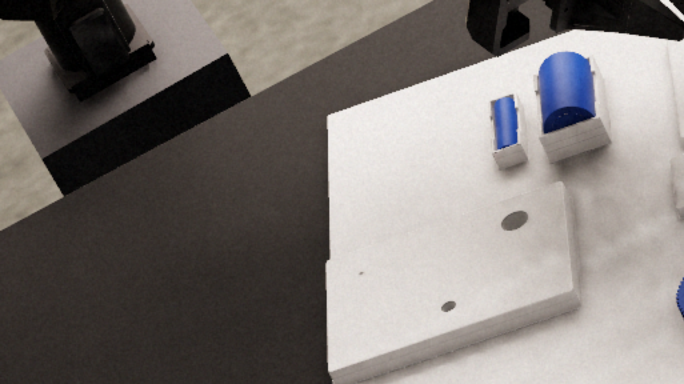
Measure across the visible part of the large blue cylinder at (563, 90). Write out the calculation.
Physical span ≈ 3.2 cm
Edge pixels: (540, 93), (594, 88)
Apparent span = √((594 - 540)² + (93 - 88)²) = 54 px
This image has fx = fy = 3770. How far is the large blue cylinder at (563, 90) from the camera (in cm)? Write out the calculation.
Depth = focal length × physical span / apparent span = 3770 × 3.2 / 54 = 223.4 cm
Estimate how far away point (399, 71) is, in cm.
238.6
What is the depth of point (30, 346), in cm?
230.7
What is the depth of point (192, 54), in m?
2.49
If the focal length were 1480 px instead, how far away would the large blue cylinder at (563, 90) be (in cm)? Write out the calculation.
Depth = focal length × physical span / apparent span = 1480 × 3.2 / 54 = 87.7 cm
